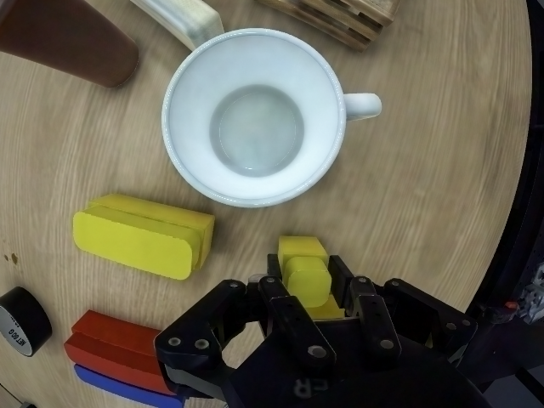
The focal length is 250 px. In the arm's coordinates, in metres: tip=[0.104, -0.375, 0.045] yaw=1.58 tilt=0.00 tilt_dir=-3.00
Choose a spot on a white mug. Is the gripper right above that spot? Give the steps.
White mug: pixel (239, 91)
Where the gripper would land: (296, 249)
Offset right in the image ≈ -0.052 m
Offset up in the image ≈ 0.121 m
Image right, in the arm's axes = (cos(yaw), sin(yaw)) = (cos(1.58), sin(1.58)) = (-0.009, 1.000)
Image up, in the arm's axes = (-sin(yaw), cos(yaw)) = (-1.000, -0.009)
Move = offset right · image right + offset up · image up = -0.052 · (-0.009, 1.000) + 0.121 · (-1.000, -0.009) = (-0.121, -0.053) m
Goal = tip + move = (0.104, -0.375) + (-0.121, -0.053) = (-0.017, -0.428) m
Distance to move = √((-0.121)² + (-0.053)²) = 0.132 m
Lined up (within 0.02 m)? 0.132 ≥ 0.02, so no
